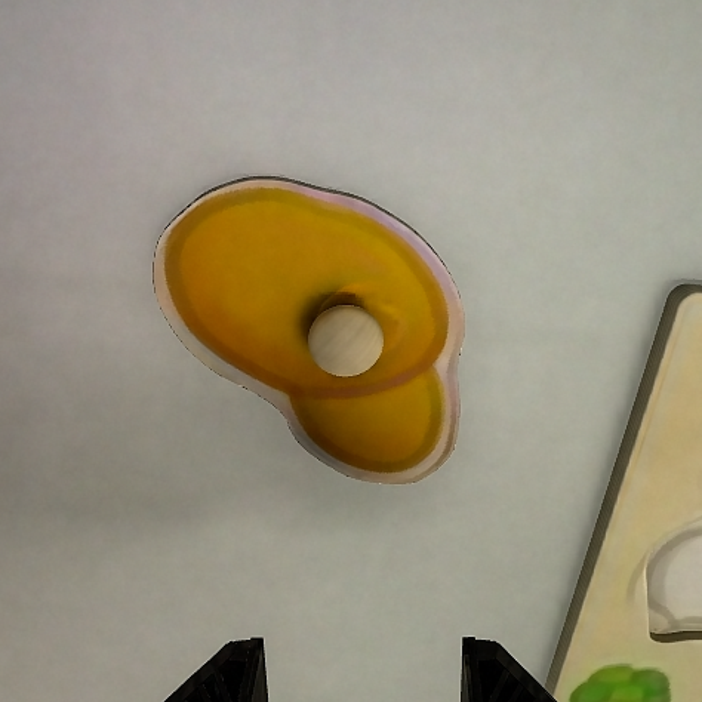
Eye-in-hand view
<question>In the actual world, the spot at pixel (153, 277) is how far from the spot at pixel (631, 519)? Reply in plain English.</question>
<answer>They're about 10.6 cm apart.</answer>
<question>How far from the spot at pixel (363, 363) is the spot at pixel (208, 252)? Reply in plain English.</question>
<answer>About 3.3 cm apart.</answer>
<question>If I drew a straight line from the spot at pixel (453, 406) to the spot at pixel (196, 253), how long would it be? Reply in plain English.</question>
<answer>Roughly 5.6 cm in a straight line.</answer>
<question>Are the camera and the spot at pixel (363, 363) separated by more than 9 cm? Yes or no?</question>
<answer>yes</answer>
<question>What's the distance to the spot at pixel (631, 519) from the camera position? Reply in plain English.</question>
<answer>It's 16.0 cm away.</answer>
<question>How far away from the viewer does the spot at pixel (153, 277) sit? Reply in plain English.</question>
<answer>13.7 cm.</answer>
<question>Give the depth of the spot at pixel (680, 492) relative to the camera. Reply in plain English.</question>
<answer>Roughly 15.8 cm from the viewpoint.</answer>
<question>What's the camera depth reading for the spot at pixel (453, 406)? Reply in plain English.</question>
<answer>Approximately 15.0 cm.</answer>
